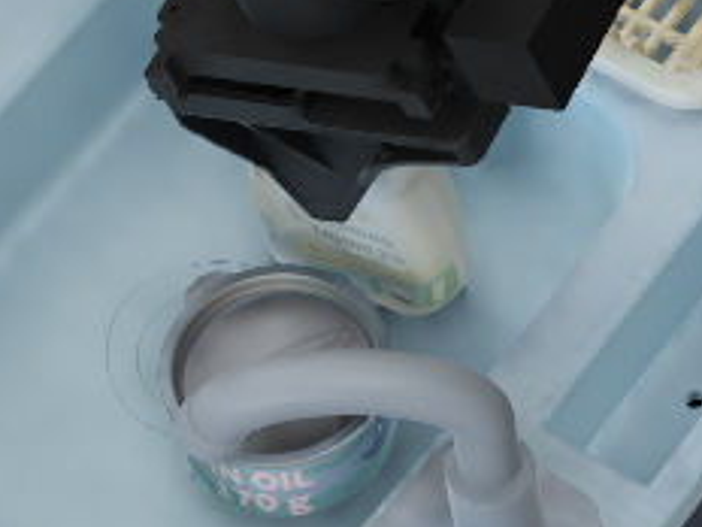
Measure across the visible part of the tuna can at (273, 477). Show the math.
True size ≈ 5.1 cm
Endpoints: (209, 490), (386, 456)
Size in pixels = √((386 - 209)² + (490 - 456)²) = 180 px
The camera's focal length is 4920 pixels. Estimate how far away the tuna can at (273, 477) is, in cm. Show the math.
Distance = focal length · true size / size in pixels = 4920 · 5.1 / 180 = 139.4 cm
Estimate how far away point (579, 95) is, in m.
1.387
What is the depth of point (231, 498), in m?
1.380
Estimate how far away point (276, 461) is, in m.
1.352
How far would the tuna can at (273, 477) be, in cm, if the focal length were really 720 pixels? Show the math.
Distance = focal length · true size / size in pixels = 720 · 5.1 / 180 = 20.4 cm
